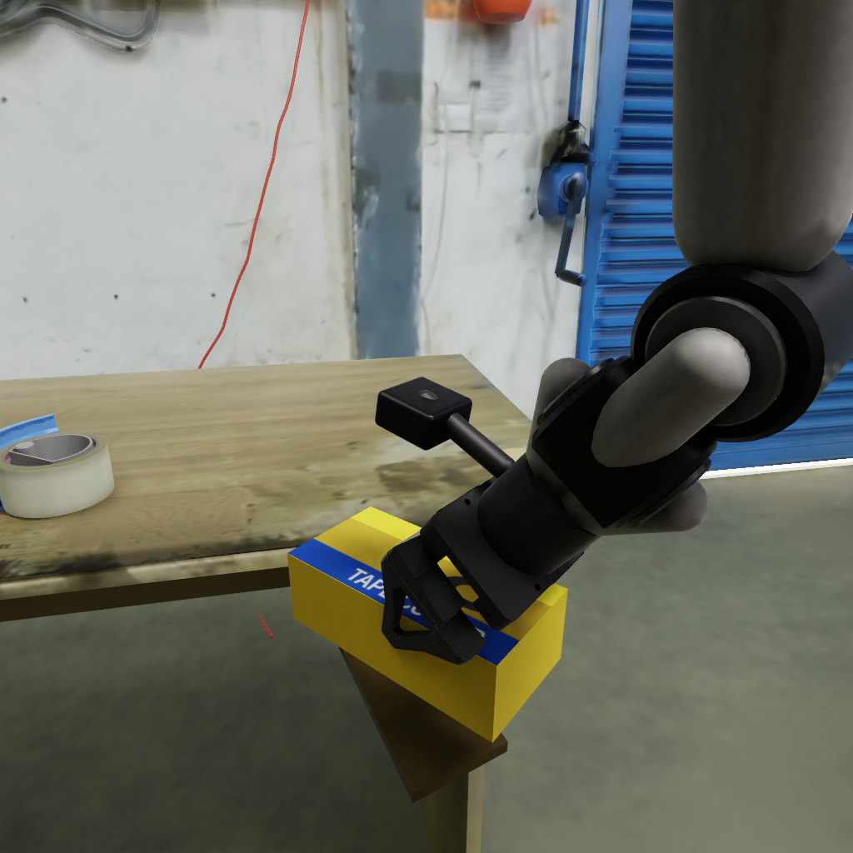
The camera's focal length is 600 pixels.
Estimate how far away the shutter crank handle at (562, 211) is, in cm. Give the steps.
Actual span ~ 34.4 cm
Edges: (561, 280), (563, 162)
Span in pixels = sqrt((563 - 561)**2 + (280 - 162)**2) = 118 px
Distance = focal length * actual span / span in pixels = 600 * 34.4 / 118 = 174.9 cm
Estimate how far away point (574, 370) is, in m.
0.245
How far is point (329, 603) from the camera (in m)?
0.399
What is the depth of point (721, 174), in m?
0.181
